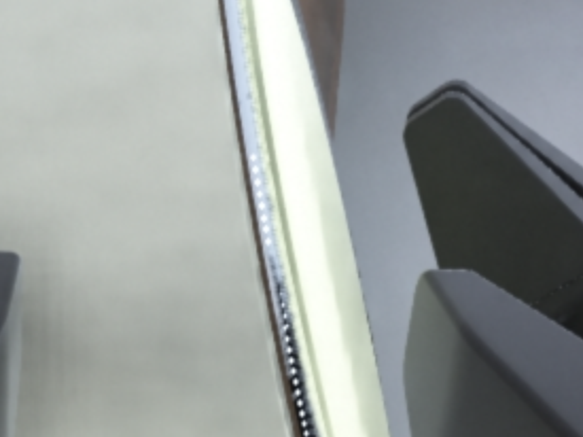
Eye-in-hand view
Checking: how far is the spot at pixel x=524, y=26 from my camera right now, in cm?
96.1

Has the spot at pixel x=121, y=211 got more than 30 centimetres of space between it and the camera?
no

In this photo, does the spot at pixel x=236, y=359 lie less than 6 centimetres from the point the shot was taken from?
no

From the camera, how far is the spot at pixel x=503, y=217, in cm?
21.9

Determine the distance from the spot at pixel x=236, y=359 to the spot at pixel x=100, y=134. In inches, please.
1.0

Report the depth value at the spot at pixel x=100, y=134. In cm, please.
12.5

